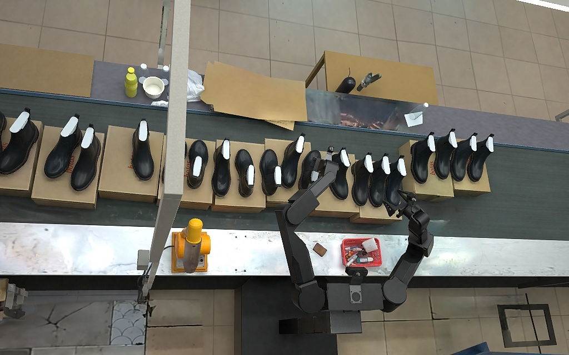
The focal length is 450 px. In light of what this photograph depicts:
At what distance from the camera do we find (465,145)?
265.3cm

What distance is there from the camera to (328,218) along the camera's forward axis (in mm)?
2506

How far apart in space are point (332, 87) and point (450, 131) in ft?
2.729

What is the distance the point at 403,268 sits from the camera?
7.035 ft

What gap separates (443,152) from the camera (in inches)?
103.34

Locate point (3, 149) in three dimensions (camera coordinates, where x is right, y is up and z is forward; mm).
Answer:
(-1231, 123, 1994)

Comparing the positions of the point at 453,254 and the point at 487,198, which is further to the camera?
the point at 487,198

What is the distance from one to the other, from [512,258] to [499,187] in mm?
465

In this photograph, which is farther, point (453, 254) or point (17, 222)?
point (453, 254)

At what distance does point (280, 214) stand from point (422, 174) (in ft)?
3.464

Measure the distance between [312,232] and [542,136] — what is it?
1.920 metres

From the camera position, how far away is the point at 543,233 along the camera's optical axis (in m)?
2.933

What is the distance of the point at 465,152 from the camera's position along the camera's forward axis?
2642 millimetres

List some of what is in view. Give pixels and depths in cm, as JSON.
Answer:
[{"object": "black boot", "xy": [66, 138], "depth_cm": 194.5}, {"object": "red plastic basket", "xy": [379, 263], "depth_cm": 243.3}, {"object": "cardboard sheet", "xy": [54, 75], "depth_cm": 228.2}, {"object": "flat cardboard sheets", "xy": [231, 96], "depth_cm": 246.9}, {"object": "shoe box", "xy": [129, 184], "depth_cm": 210.9}]

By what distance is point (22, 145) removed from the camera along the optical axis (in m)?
1.949

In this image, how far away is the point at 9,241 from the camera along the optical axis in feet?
6.529

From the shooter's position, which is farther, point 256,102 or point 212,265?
point 256,102

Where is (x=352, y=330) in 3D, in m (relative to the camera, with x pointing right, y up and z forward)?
(0.304, -0.687, 2.035)
